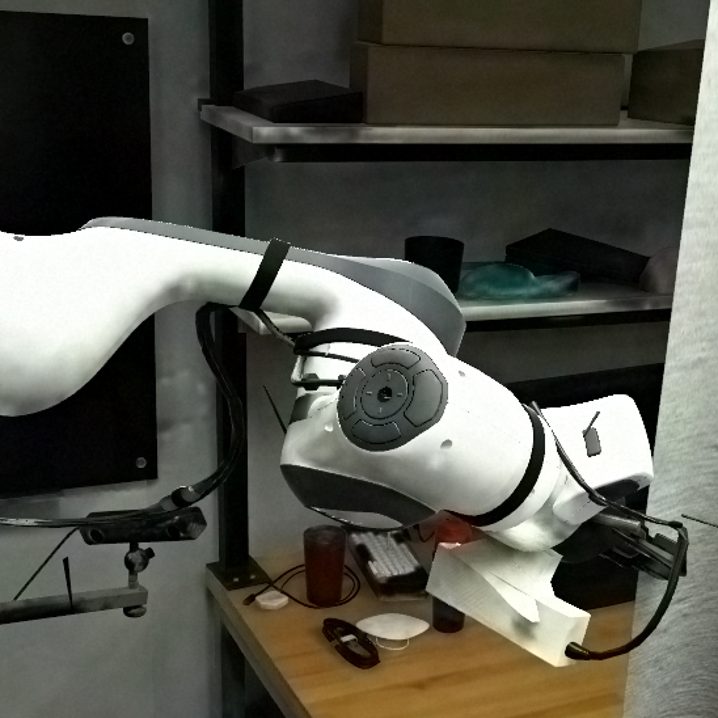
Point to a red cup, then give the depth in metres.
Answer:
(324,548), 2.578 metres

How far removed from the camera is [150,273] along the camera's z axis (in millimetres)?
836

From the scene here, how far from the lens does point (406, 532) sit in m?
2.88

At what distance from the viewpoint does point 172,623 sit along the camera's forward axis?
112.24 inches

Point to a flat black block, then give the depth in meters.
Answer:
[311,96], 2.322 meters

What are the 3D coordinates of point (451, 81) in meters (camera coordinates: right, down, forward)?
(0.169, -0.493, 2.357)

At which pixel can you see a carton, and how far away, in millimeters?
[564, 18], 2420 millimeters

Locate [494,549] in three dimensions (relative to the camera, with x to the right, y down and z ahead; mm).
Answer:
(94, 133, 894)

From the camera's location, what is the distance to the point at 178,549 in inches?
110.52

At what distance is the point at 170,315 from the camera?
8.716 feet

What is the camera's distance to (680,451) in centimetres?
98.6

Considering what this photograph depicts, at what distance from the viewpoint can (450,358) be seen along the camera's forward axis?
0.78m

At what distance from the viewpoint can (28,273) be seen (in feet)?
2.63
